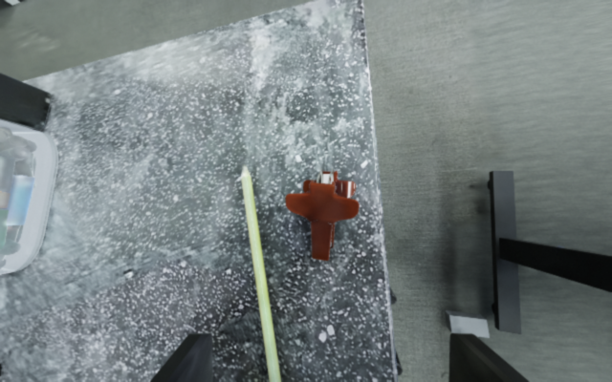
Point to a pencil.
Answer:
(248,188)

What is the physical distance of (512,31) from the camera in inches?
35.64

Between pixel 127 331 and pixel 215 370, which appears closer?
pixel 215 370

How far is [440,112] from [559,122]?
17.72 inches

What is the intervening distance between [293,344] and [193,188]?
5.59 inches

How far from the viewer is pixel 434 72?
0.961 m

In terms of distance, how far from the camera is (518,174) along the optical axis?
2.758 ft

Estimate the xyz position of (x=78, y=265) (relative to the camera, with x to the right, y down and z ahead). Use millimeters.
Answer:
(-215, 70, 187)

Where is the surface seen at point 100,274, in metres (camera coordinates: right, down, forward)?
(-0.187, 0.076, 0.180)

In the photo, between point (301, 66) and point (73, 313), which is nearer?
point (301, 66)

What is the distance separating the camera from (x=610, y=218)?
29.94 inches

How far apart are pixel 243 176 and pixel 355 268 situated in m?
0.104

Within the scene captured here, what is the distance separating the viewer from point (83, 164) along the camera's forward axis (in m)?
0.200

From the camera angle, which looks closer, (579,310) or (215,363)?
(215,363)

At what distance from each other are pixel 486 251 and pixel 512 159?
41.1 centimetres

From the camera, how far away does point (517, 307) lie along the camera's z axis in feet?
2.400

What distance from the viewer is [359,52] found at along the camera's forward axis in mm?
149

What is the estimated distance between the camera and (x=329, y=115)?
0.149 m
